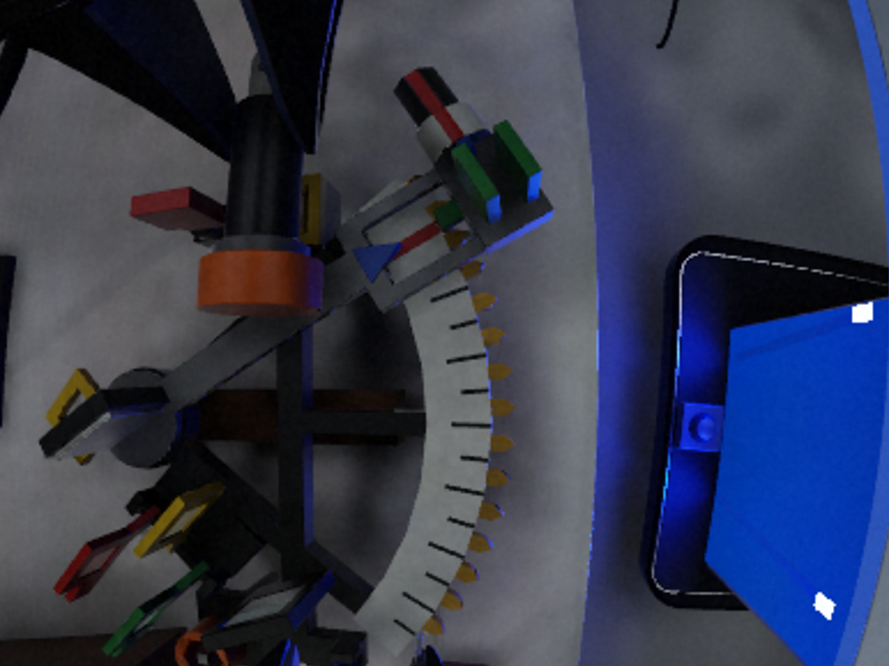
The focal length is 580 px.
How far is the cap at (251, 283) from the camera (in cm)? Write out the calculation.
True size ~ 3.1 cm
Edges: (198, 283), (321, 283)
Size in the image = 321 - 198 = 123 px
Depth = focal length * true size / size in the image = 580 * 3.1 / 123 = 14.6 cm
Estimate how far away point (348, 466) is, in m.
0.212
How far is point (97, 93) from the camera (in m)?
0.223
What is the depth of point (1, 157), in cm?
23.8
